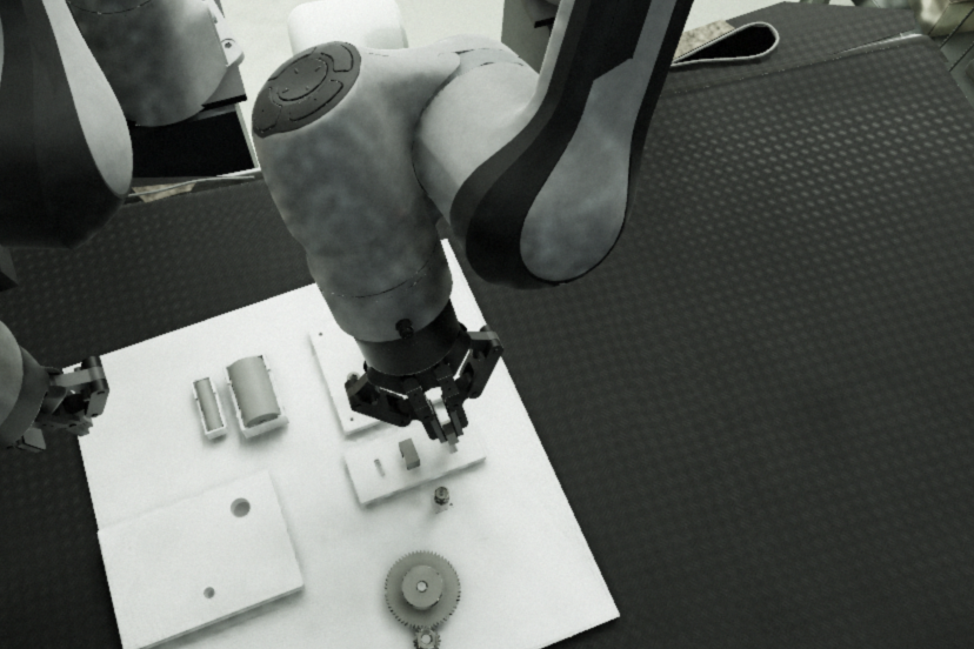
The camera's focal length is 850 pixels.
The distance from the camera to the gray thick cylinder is 74.3 cm.
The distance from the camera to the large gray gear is 68.7 cm.
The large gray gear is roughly 6.2 cm across.
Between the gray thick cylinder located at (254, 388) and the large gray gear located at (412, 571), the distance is 20.9 cm.
